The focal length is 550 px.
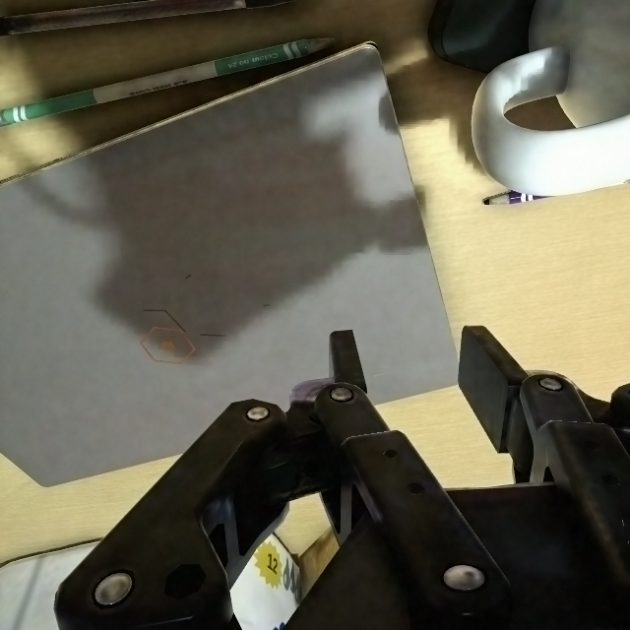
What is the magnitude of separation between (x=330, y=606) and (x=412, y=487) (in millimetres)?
22

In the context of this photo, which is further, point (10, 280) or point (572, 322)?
point (572, 322)

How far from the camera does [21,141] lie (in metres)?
0.279

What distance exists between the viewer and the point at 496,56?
24.7 centimetres

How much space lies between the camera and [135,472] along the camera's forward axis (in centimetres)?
46.3

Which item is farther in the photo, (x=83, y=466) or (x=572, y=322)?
(x=83, y=466)

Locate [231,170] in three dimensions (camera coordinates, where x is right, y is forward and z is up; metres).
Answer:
(-0.041, 0.272, 0.072)

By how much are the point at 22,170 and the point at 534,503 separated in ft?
0.969

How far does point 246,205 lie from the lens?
28.5 cm

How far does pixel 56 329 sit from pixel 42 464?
0.146 metres

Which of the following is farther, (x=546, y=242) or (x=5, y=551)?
(x=5, y=551)

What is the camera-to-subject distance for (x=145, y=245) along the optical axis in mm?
298

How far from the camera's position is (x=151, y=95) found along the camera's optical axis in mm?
266

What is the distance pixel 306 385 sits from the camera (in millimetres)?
138

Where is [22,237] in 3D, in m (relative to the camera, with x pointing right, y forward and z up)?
(-0.157, 0.293, 0.041)

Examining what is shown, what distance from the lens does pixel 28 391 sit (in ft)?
1.210

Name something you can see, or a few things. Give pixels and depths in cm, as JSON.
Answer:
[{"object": "green white pencil", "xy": [26, 111], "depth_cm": 26.3}]

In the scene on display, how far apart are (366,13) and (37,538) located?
21.13 inches
